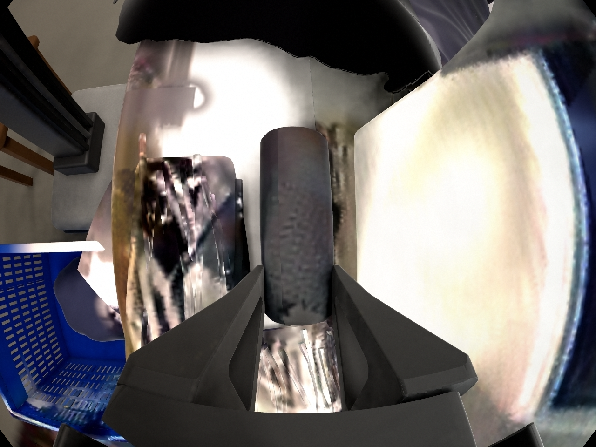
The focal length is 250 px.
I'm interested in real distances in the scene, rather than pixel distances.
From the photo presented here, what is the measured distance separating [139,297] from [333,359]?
0.390 ft

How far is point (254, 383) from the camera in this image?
0.272ft

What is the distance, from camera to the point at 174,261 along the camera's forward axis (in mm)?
115

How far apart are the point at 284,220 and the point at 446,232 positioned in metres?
0.066

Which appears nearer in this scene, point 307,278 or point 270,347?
point 307,278

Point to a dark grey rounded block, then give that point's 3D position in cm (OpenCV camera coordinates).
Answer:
(305, 213), at (0.3, -0.4, 10.2)

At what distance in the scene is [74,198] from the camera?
0.514 m

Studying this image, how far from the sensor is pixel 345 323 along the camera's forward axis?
3.79 inches

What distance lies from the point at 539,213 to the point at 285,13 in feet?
0.531

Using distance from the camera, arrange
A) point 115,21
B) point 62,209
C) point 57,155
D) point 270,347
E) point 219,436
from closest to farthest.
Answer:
1. point 219,436
2. point 270,347
3. point 57,155
4. point 62,209
5. point 115,21

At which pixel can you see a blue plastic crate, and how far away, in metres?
[91, 345], 0.629 metres

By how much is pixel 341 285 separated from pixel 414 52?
0.173 metres

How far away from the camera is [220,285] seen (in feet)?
0.401

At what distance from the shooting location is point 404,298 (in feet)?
0.352

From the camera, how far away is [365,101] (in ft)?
0.554

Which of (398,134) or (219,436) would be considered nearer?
(219,436)

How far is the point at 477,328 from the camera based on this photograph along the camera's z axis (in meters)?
0.068

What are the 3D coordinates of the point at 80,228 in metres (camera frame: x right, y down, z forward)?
(-0.642, 0.016, 0.542)

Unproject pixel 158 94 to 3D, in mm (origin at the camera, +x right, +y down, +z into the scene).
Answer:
(-84, -77, 120)
